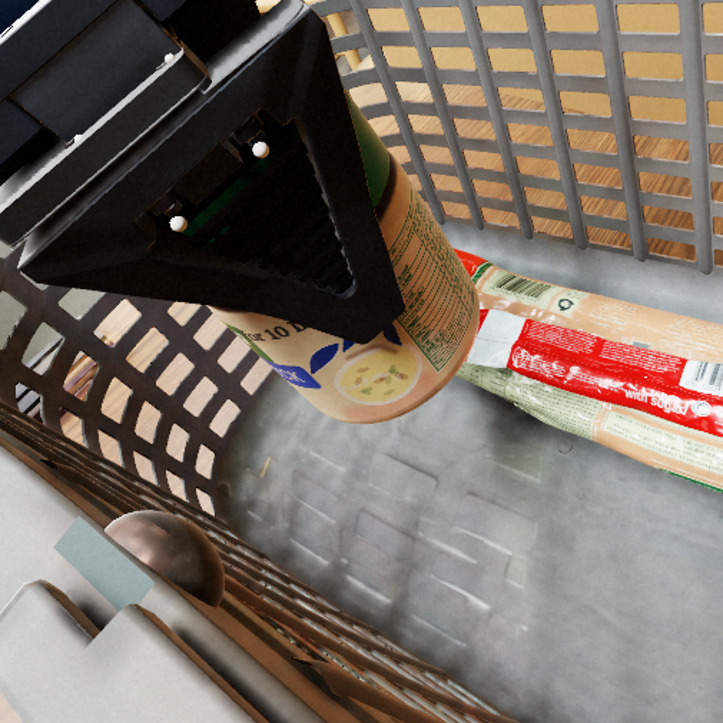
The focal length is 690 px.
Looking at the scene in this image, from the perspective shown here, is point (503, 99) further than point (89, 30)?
Yes

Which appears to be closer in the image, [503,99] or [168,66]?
[168,66]

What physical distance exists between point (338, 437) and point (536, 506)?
0.12 meters

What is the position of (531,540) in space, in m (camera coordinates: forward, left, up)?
(0.333, -0.080, -0.079)

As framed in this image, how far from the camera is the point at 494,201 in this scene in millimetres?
409

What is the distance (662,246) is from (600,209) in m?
0.06

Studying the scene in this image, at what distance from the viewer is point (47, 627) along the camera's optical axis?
92 millimetres

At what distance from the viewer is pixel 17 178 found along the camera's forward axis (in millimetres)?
131

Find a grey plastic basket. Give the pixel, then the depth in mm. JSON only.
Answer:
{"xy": [215, 666], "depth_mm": 89}

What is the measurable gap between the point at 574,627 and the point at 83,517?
25.0 cm

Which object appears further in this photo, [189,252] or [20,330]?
[20,330]

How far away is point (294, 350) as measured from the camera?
187 mm

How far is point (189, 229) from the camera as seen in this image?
16.9 centimetres

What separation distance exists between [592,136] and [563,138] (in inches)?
7.65

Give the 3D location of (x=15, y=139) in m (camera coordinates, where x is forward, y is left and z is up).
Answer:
(0.116, 0.057, 0.038)

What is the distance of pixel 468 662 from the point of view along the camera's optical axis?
0.32m

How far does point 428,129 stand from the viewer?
1.951ft

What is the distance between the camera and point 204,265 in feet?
0.47

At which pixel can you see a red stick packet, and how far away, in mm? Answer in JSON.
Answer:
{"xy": [594, 360], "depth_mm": 320}
